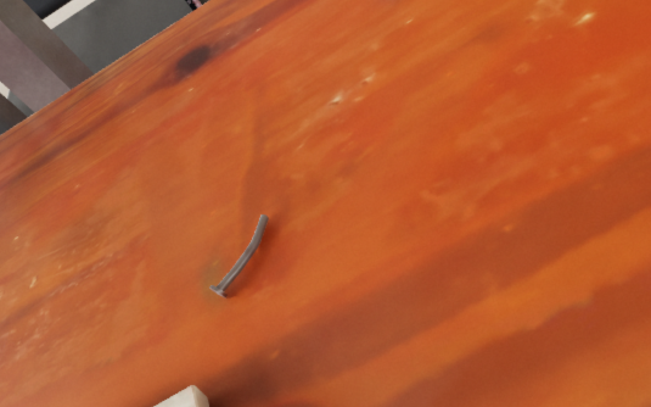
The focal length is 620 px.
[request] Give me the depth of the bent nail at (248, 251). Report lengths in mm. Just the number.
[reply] 142
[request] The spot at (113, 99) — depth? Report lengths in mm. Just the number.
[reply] 238
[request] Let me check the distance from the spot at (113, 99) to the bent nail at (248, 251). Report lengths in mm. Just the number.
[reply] 125
